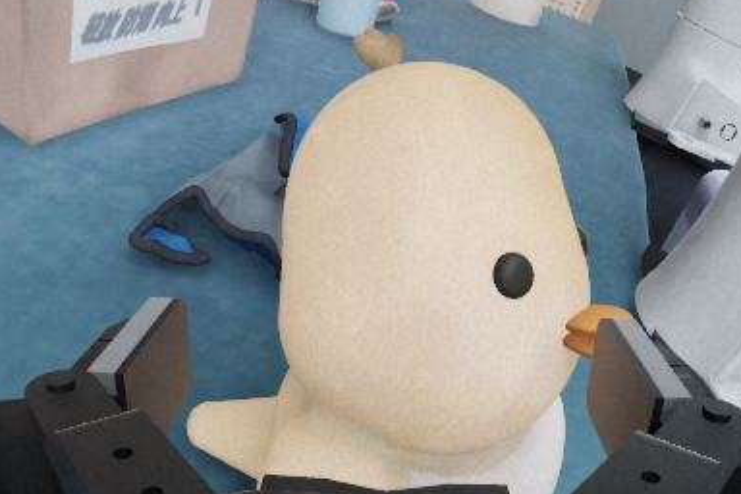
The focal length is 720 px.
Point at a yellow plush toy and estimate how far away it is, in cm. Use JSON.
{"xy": [413, 251], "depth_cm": 16.3}
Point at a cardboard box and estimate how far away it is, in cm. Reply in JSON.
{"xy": [87, 37], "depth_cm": 43.2}
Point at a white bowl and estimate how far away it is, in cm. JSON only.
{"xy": [527, 4], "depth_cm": 107.6}
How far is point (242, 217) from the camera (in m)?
0.421
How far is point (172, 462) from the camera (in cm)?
7.8
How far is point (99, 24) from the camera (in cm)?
43.5
